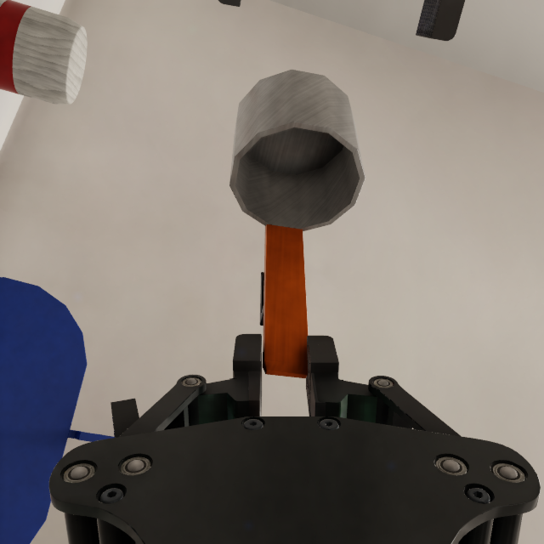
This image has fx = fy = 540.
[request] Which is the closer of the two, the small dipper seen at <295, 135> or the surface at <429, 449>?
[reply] The surface at <429, 449>
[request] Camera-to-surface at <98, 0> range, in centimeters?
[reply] Around 85.2 cm
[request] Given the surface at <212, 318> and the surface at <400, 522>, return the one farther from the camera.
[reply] The surface at <212, 318>
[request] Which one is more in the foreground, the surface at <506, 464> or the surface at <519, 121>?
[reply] The surface at <506, 464>
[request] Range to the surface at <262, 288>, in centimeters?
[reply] Around 19.1 cm
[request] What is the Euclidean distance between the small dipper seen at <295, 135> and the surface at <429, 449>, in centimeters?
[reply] Around 14.1 cm
